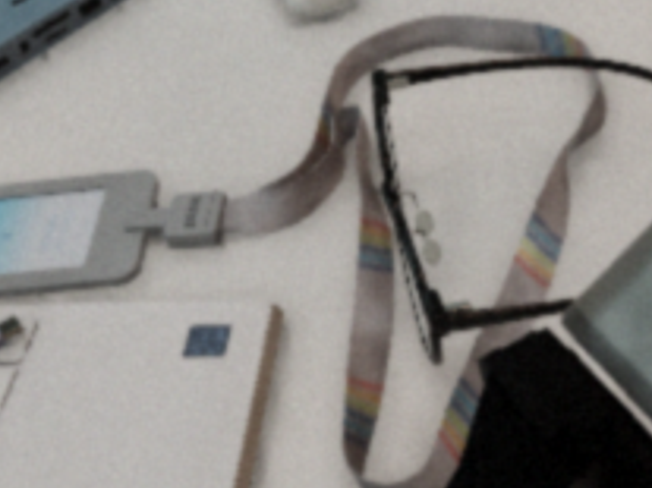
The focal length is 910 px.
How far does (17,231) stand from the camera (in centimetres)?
40.7

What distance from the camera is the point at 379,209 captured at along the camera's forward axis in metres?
0.377

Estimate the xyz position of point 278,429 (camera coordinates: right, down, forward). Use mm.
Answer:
(-16, 63, 306)

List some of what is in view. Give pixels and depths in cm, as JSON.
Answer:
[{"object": "grey lanyard", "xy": [92, 212], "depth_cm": 40.9}, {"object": "black eyeglasses", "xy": [429, 300], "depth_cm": 27.5}]

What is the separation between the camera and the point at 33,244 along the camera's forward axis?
39.9 centimetres

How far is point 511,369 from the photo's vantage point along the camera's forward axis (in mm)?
189

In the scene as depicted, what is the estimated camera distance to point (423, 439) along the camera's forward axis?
0.292 metres

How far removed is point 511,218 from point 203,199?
12.8 cm

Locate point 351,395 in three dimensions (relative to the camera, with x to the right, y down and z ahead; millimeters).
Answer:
(8, 50, 297)

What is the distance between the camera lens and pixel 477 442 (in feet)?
0.622

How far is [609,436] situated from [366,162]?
234 millimetres

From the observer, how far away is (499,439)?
0.185m

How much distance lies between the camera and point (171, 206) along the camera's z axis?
395 millimetres

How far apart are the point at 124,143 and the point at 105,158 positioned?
13 mm
